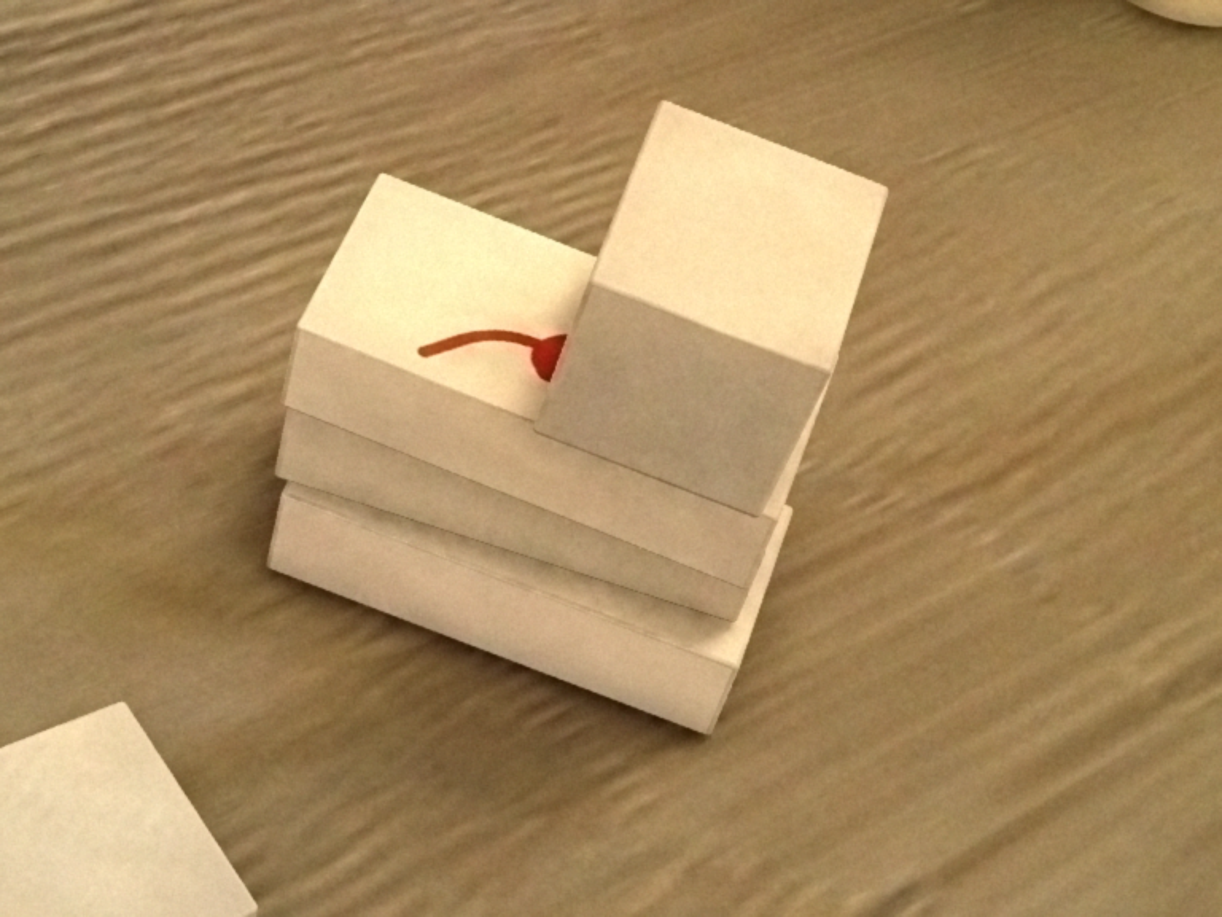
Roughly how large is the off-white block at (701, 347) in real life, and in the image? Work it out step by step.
Physical size ≈ 4.1 cm
Opposite edges: (651, 477), (780, 144)
Size in pixels = sqrt((780 - 651)^2 + (477 - 144)^2) = 357 px
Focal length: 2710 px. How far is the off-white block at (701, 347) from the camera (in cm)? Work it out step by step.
Distance = focal length * physical size / size in pixels = 2710 * 4.1 / 357 = 31.1 cm
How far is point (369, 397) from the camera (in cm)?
32.2
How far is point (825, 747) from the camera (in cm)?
35.1
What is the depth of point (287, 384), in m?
0.325
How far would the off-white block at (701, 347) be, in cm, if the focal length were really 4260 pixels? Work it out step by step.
Distance = focal length * physical size / size in pixels = 4260 * 4.1 / 357 = 48.9 cm
